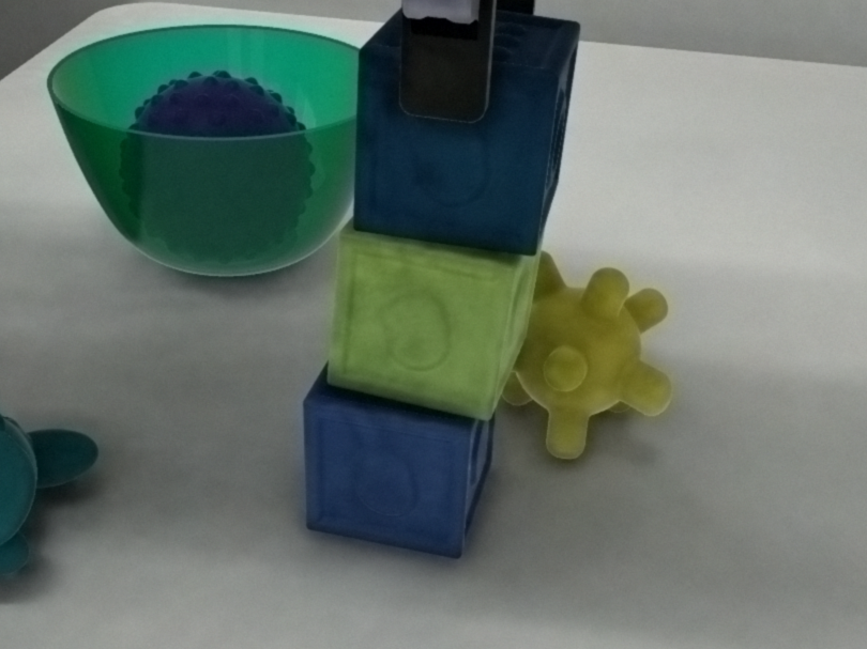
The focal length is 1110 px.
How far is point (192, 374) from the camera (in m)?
0.450
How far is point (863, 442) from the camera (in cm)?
43.6
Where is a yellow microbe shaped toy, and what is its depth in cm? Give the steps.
Position in the image: (582, 337)
Edge pixels: (568, 458), (620, 271)
Size in pixels = √((620 − 568)² + (458 − 271)²) = 194 px
Physical size ≈ 7.2 cm
Distance from the camera = focal length × physical size ÷ size in pixels = 1110 × 7.2 ÷ 194 = 41.2 cm
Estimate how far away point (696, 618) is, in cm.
35.1
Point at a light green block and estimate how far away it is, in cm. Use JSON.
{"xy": [422, 325], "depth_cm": 33.1}
